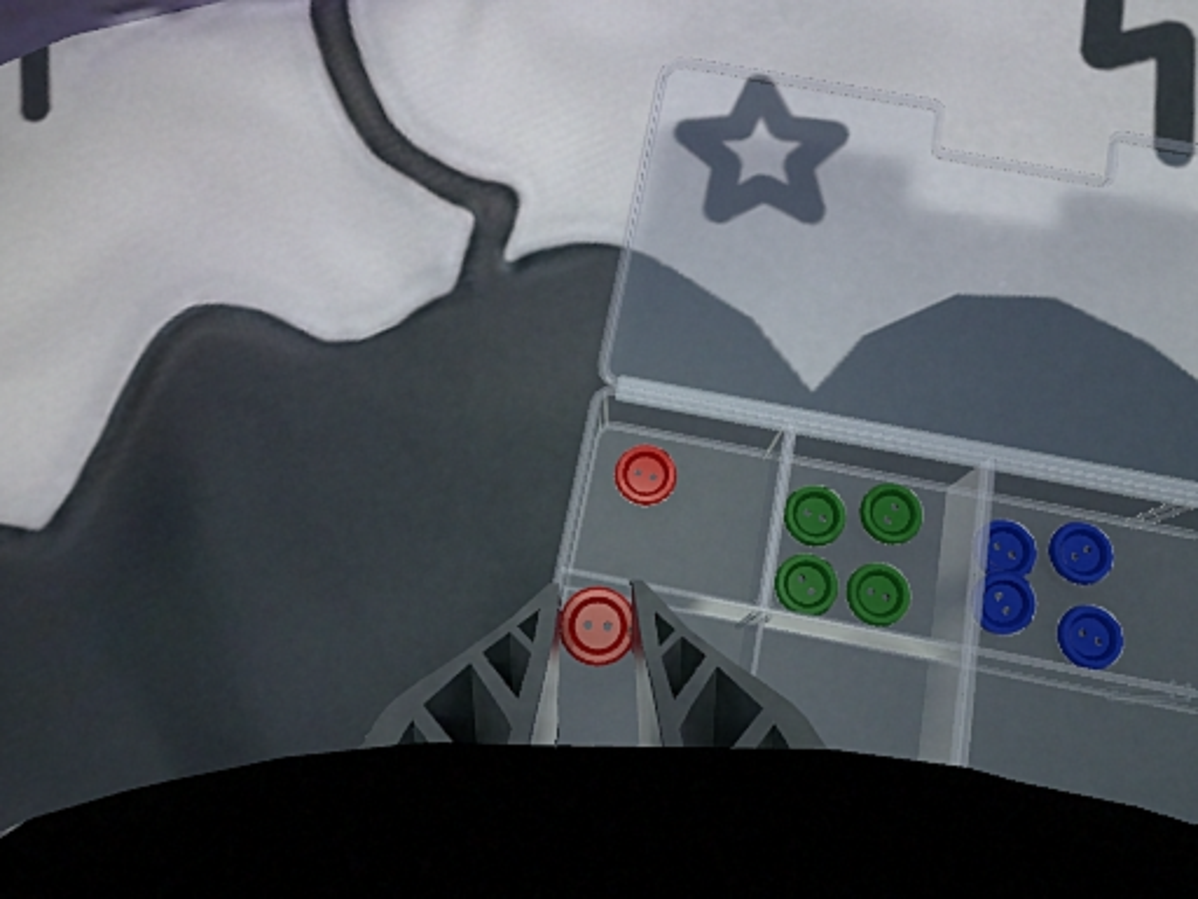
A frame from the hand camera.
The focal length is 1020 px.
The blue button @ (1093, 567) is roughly 0.011 meters across.
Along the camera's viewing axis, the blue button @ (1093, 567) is 0.180 meters out.
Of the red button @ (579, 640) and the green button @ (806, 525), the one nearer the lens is the red button.
